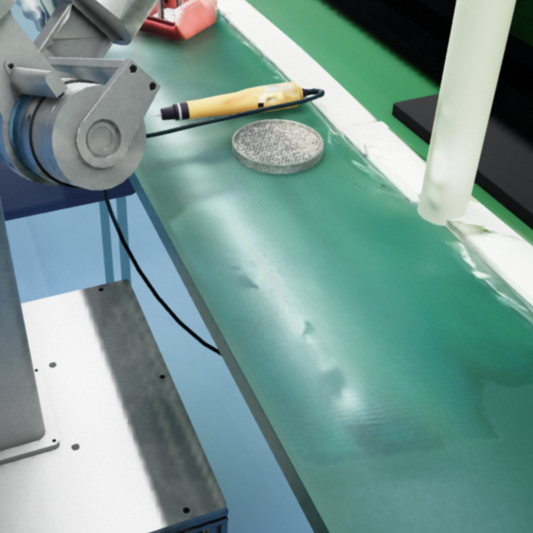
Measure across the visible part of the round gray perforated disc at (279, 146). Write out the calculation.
Real span ~ 12.3 cm
Edge pixels: (232, 146), (323, 146)
Span in pixels = 323 - 232 = 91 px
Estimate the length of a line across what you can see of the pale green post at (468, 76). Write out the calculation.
Real span ~ 5.6 cm
Edge pixels: (443, 72), (496, 82)
Span in pixels = sqrt((496 - 443)**2 + (82 - 72)**2) = 54 px
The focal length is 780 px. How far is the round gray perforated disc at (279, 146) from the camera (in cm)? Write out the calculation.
Distance from the camera = focal length * real span / span in pixels = 780 * 12.3 / 91 = 105.4 cm
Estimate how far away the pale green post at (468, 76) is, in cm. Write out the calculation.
Distance from the camera = focal length * real span / span in pixels = 780 * 5.6 / 54 = 80.9 cm
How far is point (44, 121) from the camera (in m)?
0.472
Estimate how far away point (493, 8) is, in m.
0.765
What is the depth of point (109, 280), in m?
1.949
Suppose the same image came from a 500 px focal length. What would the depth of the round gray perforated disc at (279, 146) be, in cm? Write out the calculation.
Distance from the camera = focal length * real span / span in pixels = 500 * 12.3 / 91 = 67.6 cm
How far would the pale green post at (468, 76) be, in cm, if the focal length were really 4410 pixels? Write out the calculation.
Distance from the camera = focal length * real span / span in pixels = 4410 * 5.6 / 54 = 457.3 cm
